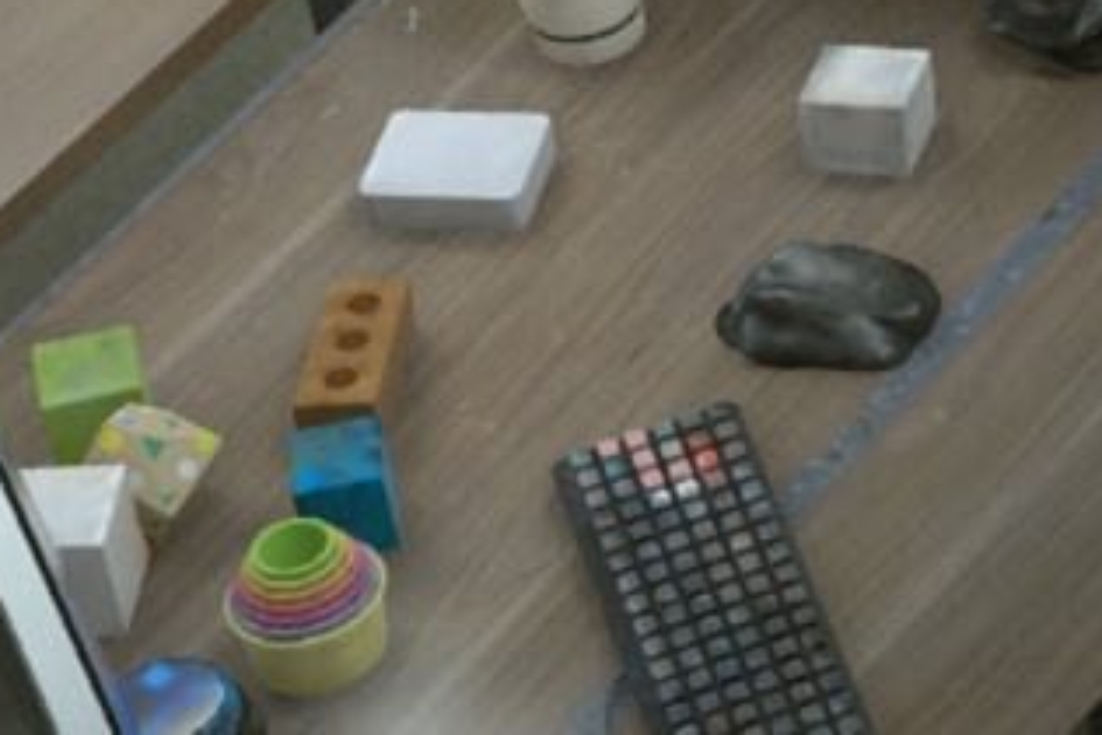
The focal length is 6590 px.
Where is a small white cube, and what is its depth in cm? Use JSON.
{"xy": [879, 134], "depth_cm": 356.4}
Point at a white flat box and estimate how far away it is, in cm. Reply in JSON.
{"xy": [505, 183], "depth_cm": 360.6}
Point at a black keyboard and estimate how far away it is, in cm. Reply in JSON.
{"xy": [690, 638], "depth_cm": 328.2}
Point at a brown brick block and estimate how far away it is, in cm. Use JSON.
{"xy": [351, 341], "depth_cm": 350.4}
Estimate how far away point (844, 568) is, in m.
3.335
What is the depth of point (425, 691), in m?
3.326
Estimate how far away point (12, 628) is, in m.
2.688
